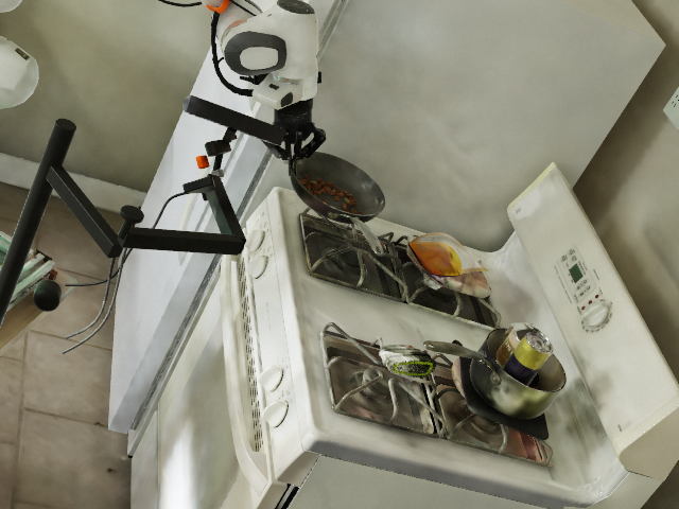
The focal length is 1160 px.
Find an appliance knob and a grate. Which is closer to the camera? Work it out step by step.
Appliance knob: pixel (591, 314), depth ≈ 220.3 cm
Grate: pixel (492, 310), depth ≈ 243.0 cm
Compare the depths: 220.3 < 243.0
Closer to the camera: appliance knob
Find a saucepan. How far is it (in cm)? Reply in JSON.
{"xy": [535, 402], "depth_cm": 207.5}
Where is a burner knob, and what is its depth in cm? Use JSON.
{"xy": [259, 266], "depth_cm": 235.0}
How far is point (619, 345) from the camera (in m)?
2.133
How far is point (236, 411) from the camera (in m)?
2.074
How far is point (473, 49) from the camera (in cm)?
240.2
